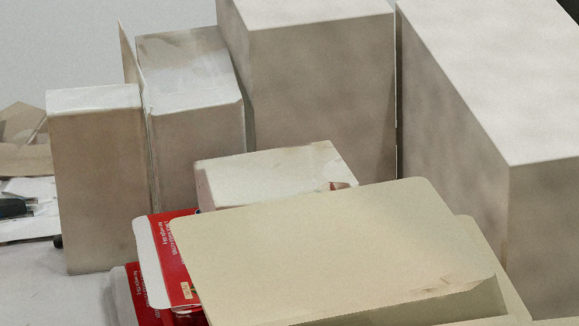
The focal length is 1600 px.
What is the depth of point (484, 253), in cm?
177.4
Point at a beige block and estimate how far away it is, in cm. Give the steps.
Pixel: (101, 114)
Edges: (54, 183), (149, 172)
Size in the image = √((149 − 54)² + (183 − 172)²) = 96 px
Physical size ≈ 12.6 cm
Depth = focal length × physical size / size in the image = 1600 × 12.6 / 96 = 210.0 cm
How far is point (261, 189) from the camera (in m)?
2.022
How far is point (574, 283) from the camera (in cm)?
190.9
